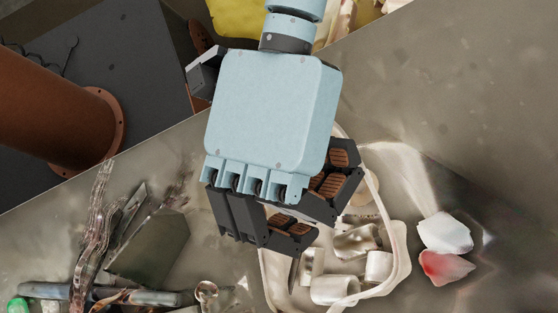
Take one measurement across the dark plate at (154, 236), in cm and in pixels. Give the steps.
True span ≈ 8.2 cm
Edge pixels: (130, 280), (171, 209)
Span in the image = √((171 - 130)² + (280 - 209)²) = 82 px
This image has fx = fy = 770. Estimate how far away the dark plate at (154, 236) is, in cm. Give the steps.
Distance = focal length × true span / span in the image = 770 × 8.2 / 82 = 77.0 cm
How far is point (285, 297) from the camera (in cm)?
73.7
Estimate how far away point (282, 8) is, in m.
0.613
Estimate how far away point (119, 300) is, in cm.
79.8
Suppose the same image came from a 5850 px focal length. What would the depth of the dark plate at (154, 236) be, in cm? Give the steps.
Distance = focal length × true span / span in the image = 5850 × 8.2 / 82 = 585.0 cm
